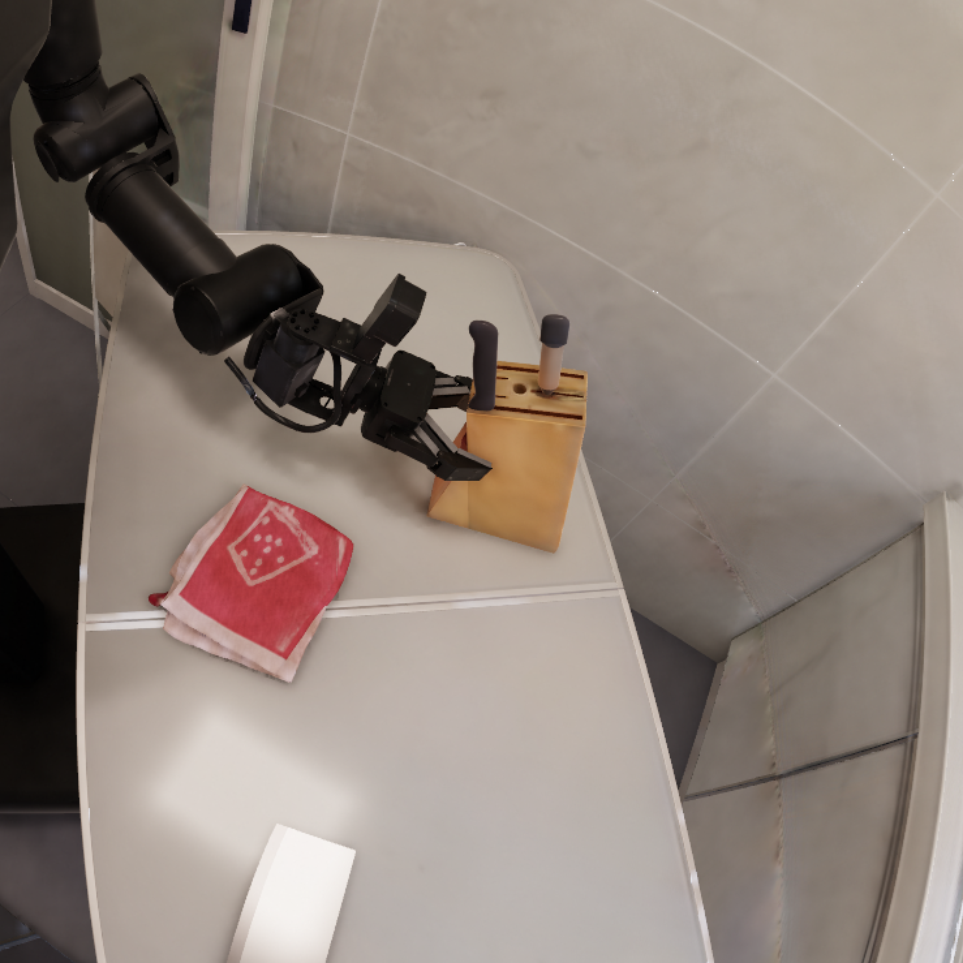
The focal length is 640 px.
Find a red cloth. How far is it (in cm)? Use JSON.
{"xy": [263, 590], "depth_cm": 61.6}
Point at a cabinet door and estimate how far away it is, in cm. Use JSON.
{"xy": [803, 704], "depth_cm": 106.7}
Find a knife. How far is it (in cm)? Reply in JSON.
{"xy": [486, 400], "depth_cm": 54.2}
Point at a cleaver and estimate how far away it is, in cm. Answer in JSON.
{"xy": [280, 895], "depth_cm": 50.2}
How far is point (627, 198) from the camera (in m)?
0.826
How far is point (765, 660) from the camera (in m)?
1.288
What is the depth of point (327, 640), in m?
0.628
